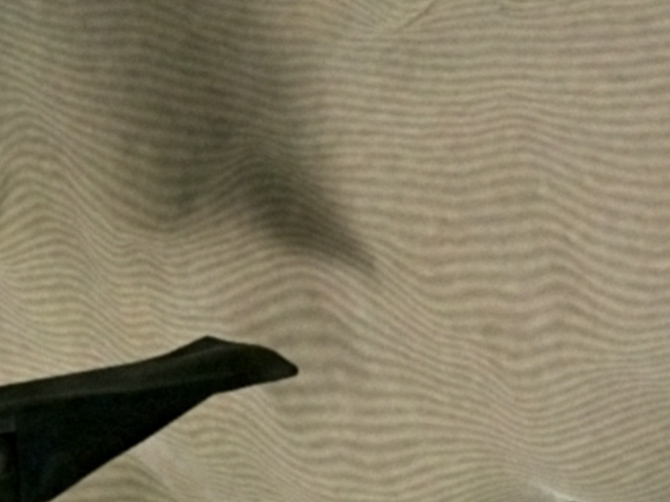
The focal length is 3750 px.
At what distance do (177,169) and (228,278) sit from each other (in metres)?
0.02

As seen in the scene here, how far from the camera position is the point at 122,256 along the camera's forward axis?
0.58m

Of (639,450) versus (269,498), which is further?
(269,498)

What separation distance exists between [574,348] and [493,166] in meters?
0.03

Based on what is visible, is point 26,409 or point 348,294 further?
point 348,294

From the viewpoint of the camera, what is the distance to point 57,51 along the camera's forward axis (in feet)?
1.91

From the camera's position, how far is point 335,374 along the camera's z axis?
22.17 inches

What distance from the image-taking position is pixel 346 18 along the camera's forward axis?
0.54 meters

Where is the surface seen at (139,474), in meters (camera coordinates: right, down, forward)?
(-0.033, 0.038, 0.635)

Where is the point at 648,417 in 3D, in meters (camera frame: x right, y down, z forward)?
(0.044, 0.023, 0.525)

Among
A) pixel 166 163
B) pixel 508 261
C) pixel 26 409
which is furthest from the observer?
pixel 166 163

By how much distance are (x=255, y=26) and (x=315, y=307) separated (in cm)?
4.5

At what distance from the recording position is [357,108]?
0.54m

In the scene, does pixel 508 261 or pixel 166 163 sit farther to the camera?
pixel 166 163

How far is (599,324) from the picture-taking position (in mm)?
516

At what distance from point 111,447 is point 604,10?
0.292ft

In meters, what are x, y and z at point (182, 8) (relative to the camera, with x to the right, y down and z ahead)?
(-0.023, -0.036, 0.562)

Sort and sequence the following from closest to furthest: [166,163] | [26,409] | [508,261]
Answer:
[26,409]
[508,261]
[166,163]

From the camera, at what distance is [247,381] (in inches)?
20.67

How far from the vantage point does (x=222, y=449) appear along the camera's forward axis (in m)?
0.59

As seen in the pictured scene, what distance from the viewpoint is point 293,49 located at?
1.800 ft

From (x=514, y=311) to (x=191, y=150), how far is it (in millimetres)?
65

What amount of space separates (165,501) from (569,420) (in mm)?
122
